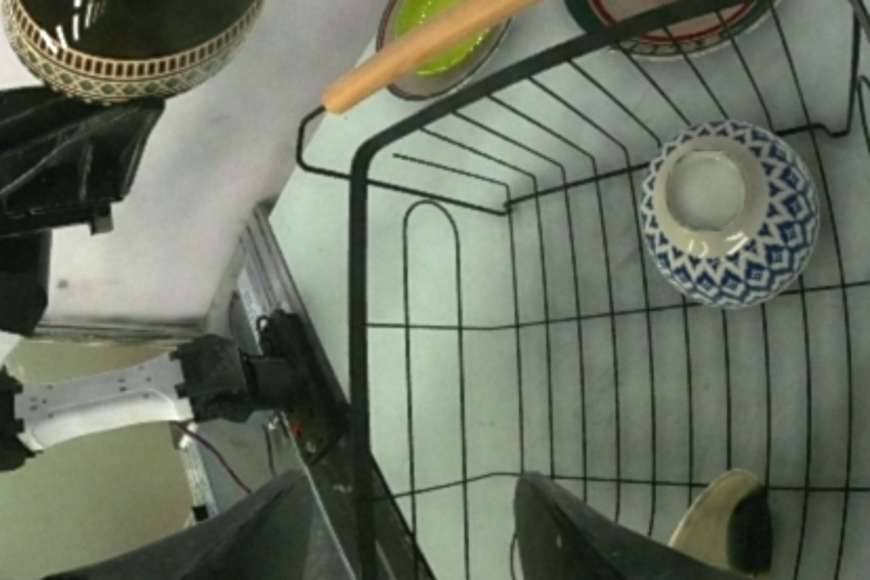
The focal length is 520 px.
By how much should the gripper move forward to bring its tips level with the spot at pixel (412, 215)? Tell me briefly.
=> 400mm along the approach axis.
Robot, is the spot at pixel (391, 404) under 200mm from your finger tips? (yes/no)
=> No.
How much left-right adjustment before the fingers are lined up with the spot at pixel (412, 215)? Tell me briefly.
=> Maybe 8mm to the left.
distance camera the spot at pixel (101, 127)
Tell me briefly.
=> The depth is 158mm.
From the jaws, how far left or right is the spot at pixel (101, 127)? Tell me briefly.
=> 117mm to the left, roughly.
